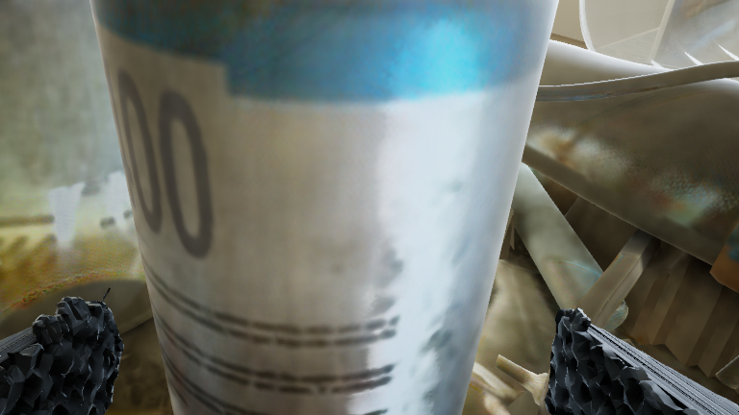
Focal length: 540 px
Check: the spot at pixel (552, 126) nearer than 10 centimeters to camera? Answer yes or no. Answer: No.
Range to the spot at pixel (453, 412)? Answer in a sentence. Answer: Seen from the camera, the spot at pixel (453, 412) lies at a depth of 10.6 centimeters.
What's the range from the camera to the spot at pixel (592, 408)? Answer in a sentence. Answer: From the lens, the spot at pixel (592, 408) is about 8.4 centimeters away.
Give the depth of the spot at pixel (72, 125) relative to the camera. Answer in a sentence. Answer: In this image, the depth of the spot at pixel (72, 125) is roughly 15.6 centimeters.
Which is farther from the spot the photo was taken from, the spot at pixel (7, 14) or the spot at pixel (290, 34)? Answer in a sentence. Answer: Of the spot at pixel (7, 14) and the spot at pixel (290, 34), the one farther from the camera is the spot at pixel (7, 14).
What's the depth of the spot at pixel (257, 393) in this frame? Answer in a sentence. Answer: The distance between the camera and the spot at pixel (257, 393) comes out to 8.3 centimeters.
